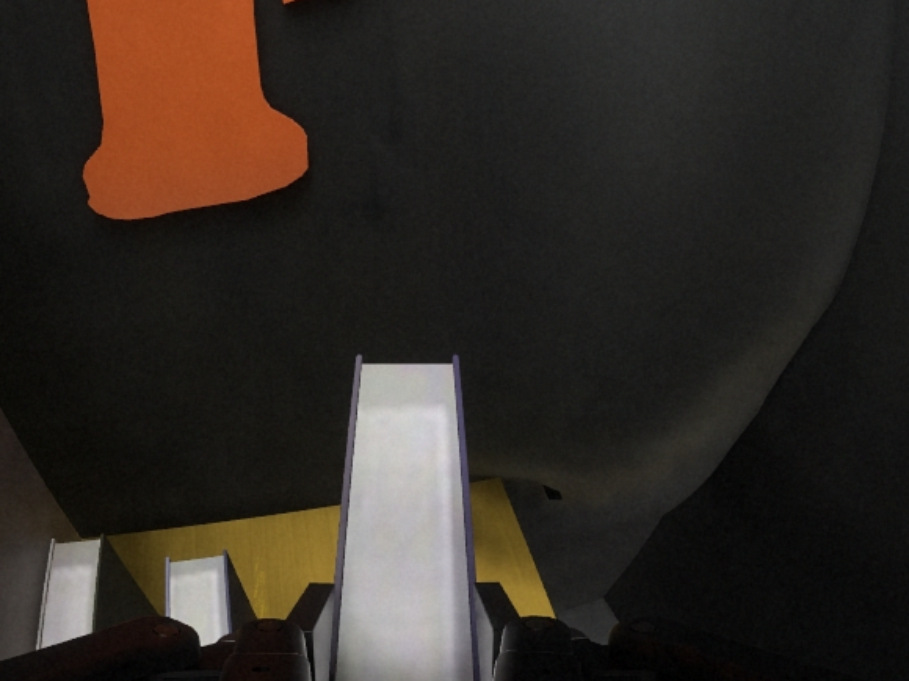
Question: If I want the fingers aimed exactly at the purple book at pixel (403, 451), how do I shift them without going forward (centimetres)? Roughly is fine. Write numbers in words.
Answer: left by zero centimetres / up by four centimetres

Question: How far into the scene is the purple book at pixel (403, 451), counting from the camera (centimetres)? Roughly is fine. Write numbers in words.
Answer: eighteen centimetres

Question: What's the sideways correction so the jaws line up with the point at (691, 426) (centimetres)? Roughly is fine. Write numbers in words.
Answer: right by twenty-one centimetres

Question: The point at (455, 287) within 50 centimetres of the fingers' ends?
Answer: yes

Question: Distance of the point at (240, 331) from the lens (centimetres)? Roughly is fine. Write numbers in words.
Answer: forty-eight centimetres

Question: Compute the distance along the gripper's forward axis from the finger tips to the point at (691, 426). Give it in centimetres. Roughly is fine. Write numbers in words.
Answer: twenty-eight centimetres

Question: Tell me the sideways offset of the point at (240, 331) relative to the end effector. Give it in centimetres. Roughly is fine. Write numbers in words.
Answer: left by fourteen centimetres

